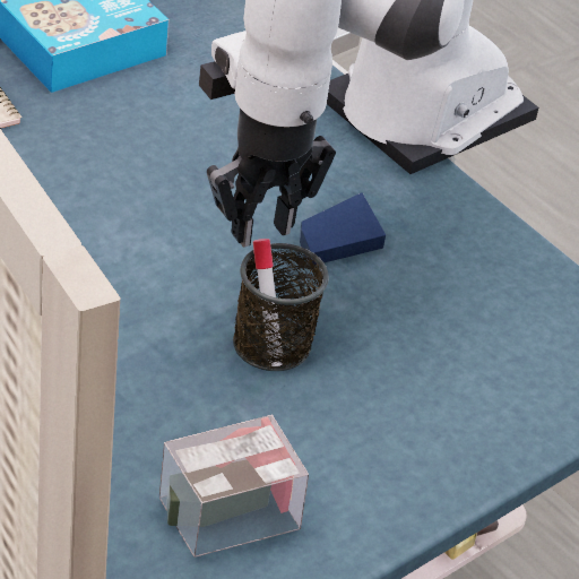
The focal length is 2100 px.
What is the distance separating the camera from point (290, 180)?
2061 mm

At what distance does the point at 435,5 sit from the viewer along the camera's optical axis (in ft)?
6.327

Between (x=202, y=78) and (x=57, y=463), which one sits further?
(x=202, y=78)

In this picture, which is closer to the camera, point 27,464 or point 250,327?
point 27,464

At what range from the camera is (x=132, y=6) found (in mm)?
2508

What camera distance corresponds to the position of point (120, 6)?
2505mm

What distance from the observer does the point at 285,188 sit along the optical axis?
2.085 metres

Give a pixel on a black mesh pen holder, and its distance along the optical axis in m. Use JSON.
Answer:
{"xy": [295, 353], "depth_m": 2.145}

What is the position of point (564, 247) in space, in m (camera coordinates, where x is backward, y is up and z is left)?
(-3.513, 0.071, -0.462)

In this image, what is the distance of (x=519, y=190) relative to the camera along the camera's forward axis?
361.2cm

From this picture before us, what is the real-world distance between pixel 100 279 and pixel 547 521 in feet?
7.680

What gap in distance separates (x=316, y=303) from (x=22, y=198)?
131.8cm

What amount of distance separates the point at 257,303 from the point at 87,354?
4.347 feet

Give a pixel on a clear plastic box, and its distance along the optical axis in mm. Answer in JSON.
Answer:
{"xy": [204, 478], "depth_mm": 1926}

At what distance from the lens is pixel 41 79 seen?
2462 millimetres

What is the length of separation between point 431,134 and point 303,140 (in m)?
0.443

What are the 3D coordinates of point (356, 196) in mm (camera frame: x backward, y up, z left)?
(-2344, 104, -75)

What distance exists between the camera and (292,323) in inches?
86.77

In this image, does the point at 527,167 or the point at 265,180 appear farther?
the point at 527,167
